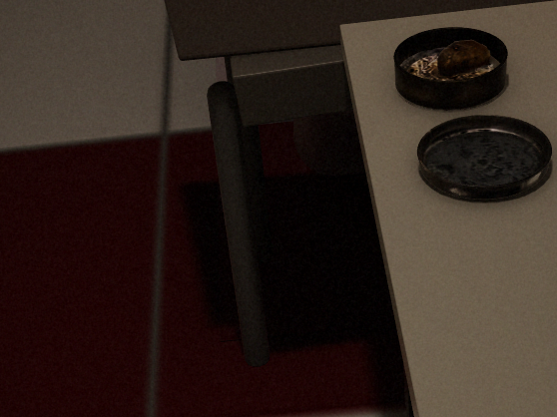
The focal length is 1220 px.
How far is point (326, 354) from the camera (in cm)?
103.8
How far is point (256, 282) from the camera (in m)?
0.98
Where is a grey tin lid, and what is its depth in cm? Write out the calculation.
Location: (465, 168)
Endpoints: (418, 157), (550, 157)
Span in the image = 550 - 418 = 132 px
Actual span ≈ 7.0 cm
Distance from the camera = focal length * actual span / span in the image = 1220 * 7.0 / 132 = 64.7 cm
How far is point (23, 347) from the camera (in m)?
1.09
